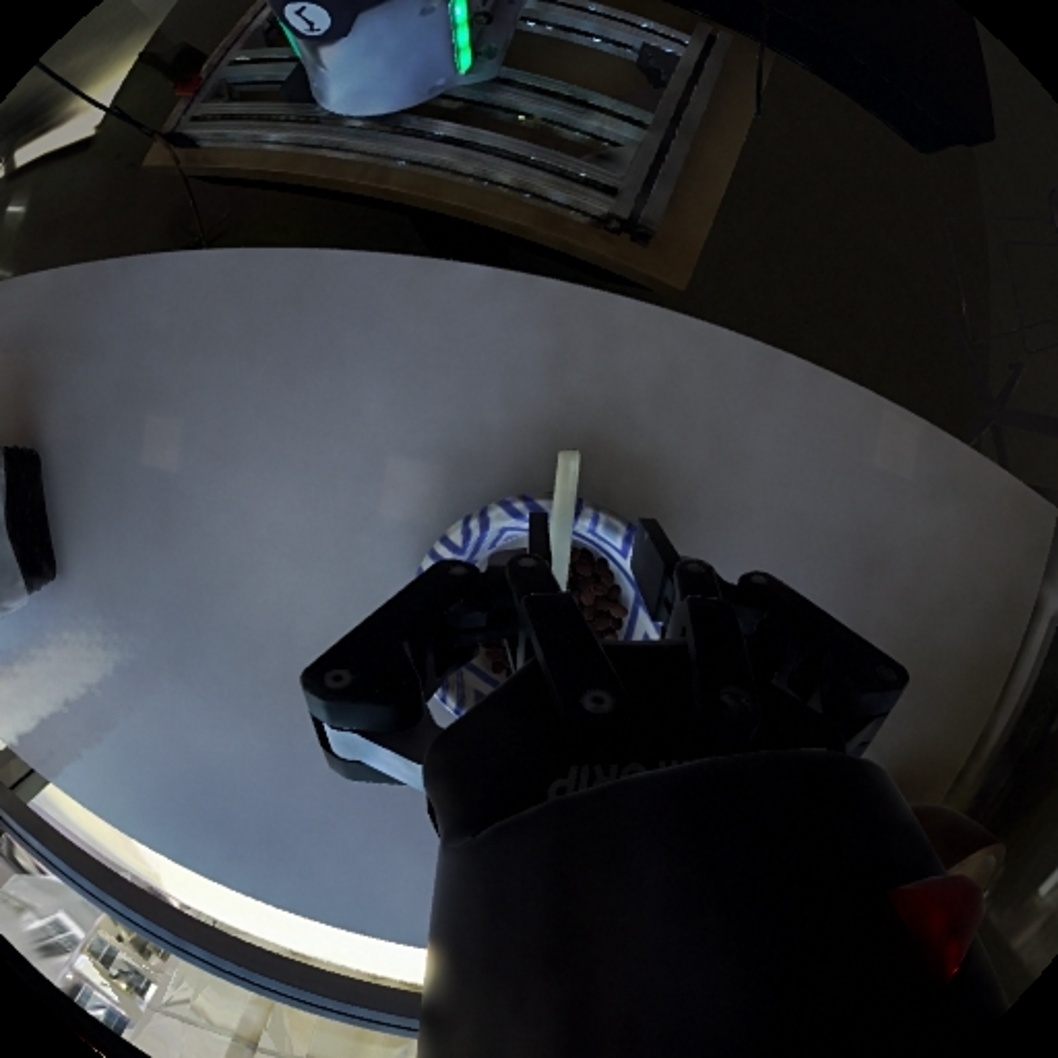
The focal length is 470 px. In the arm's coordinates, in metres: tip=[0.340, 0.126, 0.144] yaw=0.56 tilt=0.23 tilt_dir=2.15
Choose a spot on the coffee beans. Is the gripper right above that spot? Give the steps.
Coffee beans: pixel (585, 567)
Where the gripper would land: (571, 513)
Error right in the picture ~ 0.014 m
Error up in the picture ~ -0.036 m
Picture right, in the arm's axes = (cos(yaw), sin(yaw)) = (cos(0.56), sin(0.56)) = (0.847, 0.531)
Picture up, in the arm's axes = (-sin(yaw), cos(yaw)) = (-0.531, 0.847)
Move = error right * picture right + error up * picture up = 0.014 * (0.847, 0.531) + (-0.036) * (-0.531, 0.847) = (0.031, -0.023) m
New position = tip + move = (0.340, 0.126) + (0.031, -0.023) = (0.371, 0.103) m
Distance to move = sqrt(0.031**2 + (-0.023)**2) = 0.039 m
Lined up (within 0.02 m)? 0.039 >= 0.02, so no
